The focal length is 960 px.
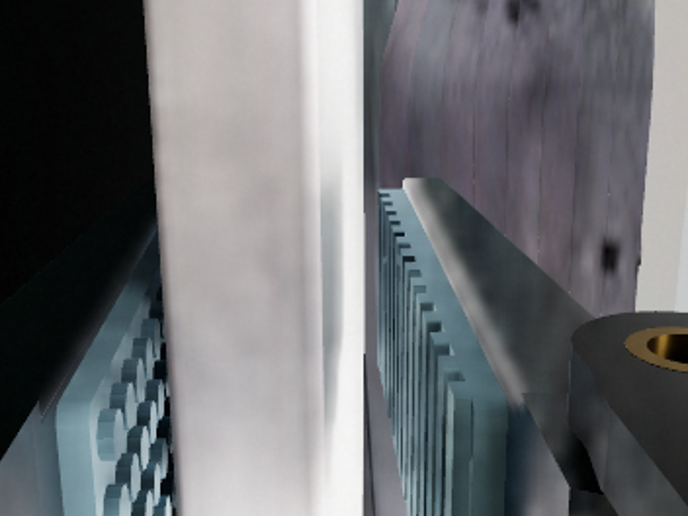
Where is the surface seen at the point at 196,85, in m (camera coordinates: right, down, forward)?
(-0.011, -0.013, 0.069)

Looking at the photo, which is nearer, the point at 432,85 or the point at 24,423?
the point at 24,423

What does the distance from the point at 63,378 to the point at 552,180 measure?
0.330 m

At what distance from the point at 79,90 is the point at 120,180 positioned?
0.88 inches

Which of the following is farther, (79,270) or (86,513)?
(79,270)

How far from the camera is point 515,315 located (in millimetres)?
68

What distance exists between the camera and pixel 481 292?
0.073 m

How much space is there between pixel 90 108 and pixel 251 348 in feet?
0.351

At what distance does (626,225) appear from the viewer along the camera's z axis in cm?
37.1

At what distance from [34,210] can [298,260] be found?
0.094 metres

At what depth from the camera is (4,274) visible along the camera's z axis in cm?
14.8

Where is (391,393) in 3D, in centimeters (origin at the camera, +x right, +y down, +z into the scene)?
(0.5, 1.4, 9.9)

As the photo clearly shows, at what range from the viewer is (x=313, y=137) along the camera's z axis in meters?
0.071

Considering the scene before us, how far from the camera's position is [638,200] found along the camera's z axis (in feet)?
1.199

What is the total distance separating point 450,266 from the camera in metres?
0.079

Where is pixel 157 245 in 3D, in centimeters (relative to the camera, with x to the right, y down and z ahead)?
(-1.7, -0.1, 8.9)

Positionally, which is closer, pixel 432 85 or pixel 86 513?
pixel 86 513

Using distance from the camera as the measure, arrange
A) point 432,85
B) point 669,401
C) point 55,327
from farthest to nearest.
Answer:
1. point 432,85
2. point 55,327
3. point 669,401

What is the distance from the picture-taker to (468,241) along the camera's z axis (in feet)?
0.284

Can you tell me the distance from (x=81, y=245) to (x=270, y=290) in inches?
0.87

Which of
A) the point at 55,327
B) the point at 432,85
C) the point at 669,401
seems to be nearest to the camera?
the point at 669,401

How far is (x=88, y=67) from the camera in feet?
0.551
